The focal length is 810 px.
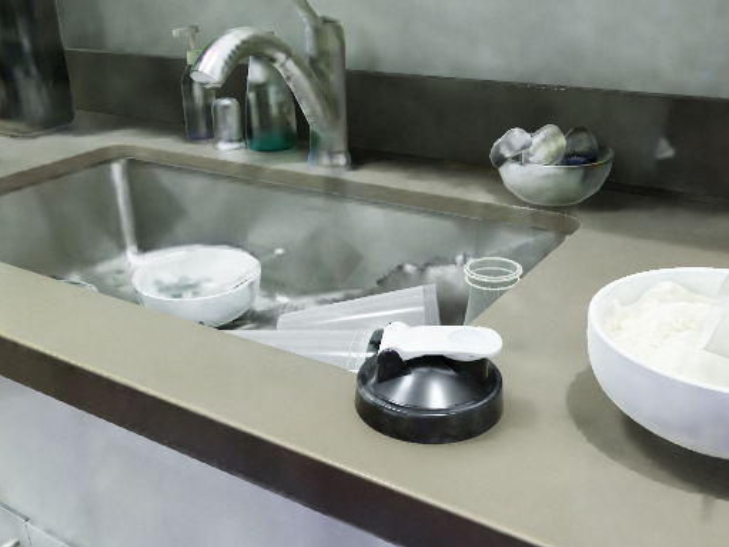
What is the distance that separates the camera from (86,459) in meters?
0.646

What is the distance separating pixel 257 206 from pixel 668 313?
0.689 m

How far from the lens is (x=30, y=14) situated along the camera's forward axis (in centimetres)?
121.0

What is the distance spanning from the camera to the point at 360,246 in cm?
102.4

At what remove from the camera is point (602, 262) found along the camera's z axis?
0.743 m

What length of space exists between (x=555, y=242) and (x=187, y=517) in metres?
0.490

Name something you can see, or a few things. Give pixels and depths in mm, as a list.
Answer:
- small bowl (521,177): 869 mm
- bottle lid (465,389): 496 mm

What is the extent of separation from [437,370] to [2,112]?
1003mm

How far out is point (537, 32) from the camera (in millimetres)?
973

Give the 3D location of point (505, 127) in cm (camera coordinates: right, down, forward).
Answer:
(17.5, -18.0, 101.5)

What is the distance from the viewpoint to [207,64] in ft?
2.760

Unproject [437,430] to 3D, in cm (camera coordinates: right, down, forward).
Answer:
(4.4, 9.4, 48.3)

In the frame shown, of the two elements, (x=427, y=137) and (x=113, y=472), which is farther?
(x=427, y=137)

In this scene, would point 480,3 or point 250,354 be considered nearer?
point 250,354

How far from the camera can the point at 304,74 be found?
97.4cm

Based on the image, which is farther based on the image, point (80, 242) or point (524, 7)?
point (80, 242)

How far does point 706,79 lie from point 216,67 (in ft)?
1.725

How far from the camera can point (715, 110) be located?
879 millimetres
